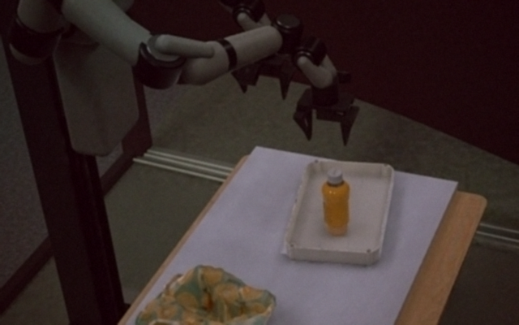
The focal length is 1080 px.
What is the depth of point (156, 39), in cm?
191.3
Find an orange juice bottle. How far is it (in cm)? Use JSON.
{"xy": [338, 225], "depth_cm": 227.2}
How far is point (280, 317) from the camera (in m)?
2.123
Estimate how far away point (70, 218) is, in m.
2.482
